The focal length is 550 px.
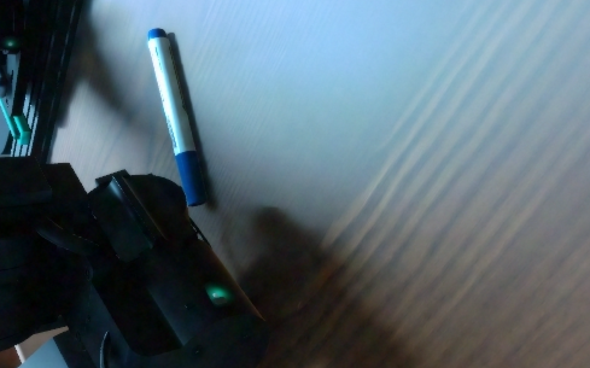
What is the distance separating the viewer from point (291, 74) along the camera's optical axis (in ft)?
1.066

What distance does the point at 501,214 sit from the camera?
0.228 m

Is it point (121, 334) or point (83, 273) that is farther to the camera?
point (83, 273)

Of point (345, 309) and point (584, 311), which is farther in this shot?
point (345, 309)

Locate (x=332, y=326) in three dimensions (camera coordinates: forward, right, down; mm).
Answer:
(316, 22, 80)

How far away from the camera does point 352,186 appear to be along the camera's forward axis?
0.965ft

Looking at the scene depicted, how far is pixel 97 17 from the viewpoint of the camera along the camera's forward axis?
1.754ft

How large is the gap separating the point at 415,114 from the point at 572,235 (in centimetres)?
9.0

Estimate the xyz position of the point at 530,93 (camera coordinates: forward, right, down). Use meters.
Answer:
(0.212, 0.095, -0.036)

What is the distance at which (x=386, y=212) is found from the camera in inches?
10.92

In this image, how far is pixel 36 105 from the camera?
630 millimetres

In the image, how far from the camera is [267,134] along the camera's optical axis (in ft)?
1.141

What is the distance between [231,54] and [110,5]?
0.202 m

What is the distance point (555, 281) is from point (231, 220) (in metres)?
0.228

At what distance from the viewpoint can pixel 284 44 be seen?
0.328m

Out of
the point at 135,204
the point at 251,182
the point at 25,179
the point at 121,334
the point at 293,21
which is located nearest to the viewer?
the point at 121,334

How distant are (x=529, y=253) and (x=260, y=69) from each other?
201mm
